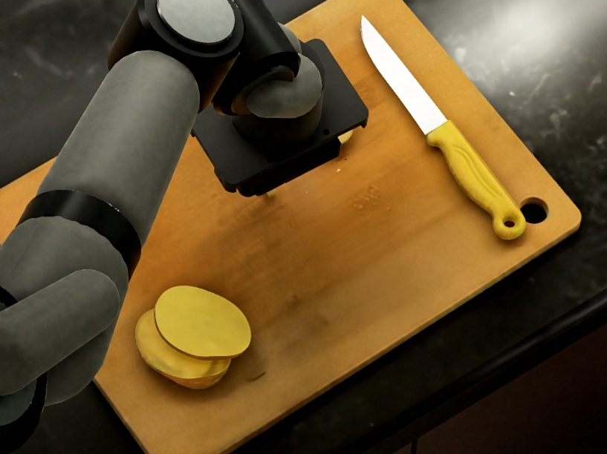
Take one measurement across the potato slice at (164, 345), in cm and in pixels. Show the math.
Physical span ≈ 5.9 cm
Edges: (136, 327), (213, 377)
Span in the image = √((213 - 136)² + (377 - 327)²) = 92 px
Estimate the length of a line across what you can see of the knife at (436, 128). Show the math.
Physical span ≈ 2.1 cm
Edges: (424, 138), (448, 120)
Span in the image = √((448 - 424)² + (138 - 120)²) = 30 px
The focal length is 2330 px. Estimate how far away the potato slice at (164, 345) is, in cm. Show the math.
Depth = focal length × physical span / span in the image = 2330 × 5.9 / 92 = 149.4 cm
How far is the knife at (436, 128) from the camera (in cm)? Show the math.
Depth = focal length × physical span / span in the image = 2330 × 2.1 / 30 = 163.1 cm
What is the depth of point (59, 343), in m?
1.08
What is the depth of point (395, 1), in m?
1.62
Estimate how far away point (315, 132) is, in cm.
144.3
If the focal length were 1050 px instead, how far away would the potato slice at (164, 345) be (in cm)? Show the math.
Depth = focal length × physical span / span in the image = 1050 × 5.9 / 92 = 67.3 cm
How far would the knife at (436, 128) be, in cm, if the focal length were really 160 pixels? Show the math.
Depth = focal length × physical span / span in the image = 160 × 2.1 / 30 = 11.2 cm
